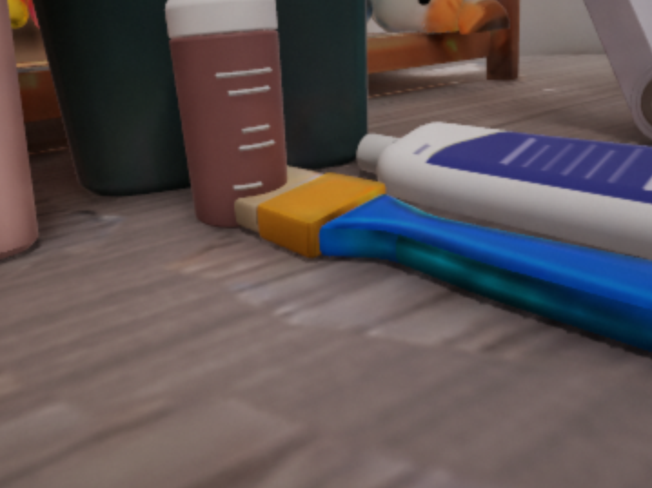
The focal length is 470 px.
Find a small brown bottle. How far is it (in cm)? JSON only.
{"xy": [218, 149], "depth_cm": 16.4}
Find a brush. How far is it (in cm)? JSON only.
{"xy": [345, 214], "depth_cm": 14.8}
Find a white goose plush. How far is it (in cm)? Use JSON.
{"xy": [404, 4], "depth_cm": 45.7}
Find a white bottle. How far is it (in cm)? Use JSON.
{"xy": [551, 180], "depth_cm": 14.8}
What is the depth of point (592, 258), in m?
0.110
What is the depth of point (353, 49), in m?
0.228
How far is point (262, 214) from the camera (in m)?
0.157
